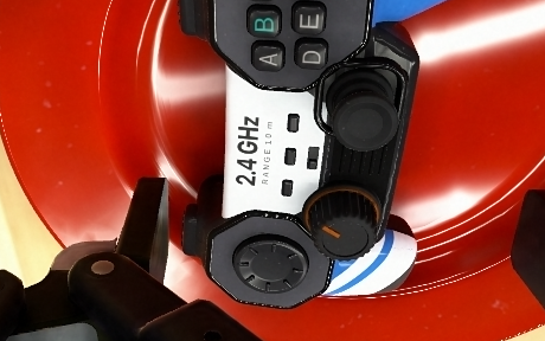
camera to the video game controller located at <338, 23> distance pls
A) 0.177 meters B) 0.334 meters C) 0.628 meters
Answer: A
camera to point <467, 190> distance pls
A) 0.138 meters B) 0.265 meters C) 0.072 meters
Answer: B
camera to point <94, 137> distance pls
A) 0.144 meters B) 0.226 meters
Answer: B
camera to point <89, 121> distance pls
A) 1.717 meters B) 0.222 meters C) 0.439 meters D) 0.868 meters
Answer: B
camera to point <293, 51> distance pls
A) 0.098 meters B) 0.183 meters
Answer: B
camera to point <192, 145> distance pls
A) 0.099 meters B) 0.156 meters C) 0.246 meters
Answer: C
